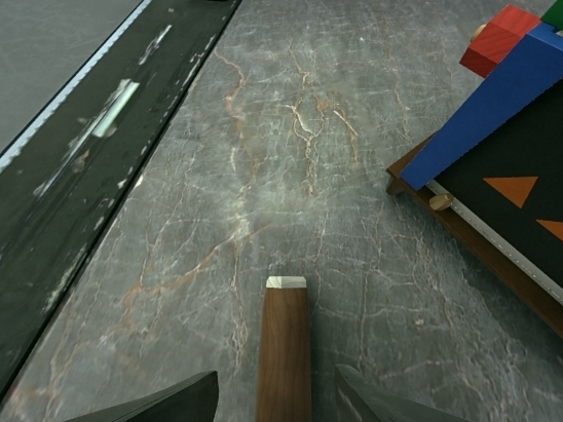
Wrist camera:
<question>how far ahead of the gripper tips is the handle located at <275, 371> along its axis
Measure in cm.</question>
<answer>1.8 centimeters</answer>
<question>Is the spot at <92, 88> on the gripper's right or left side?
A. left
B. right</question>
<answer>A</answer>
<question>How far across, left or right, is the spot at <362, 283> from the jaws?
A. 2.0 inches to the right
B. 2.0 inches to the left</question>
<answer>A</answer>
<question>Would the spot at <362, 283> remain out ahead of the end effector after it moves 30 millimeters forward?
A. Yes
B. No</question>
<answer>A</answer>
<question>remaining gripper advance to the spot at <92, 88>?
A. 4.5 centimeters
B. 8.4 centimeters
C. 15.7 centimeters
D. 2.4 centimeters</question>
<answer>C</answer>
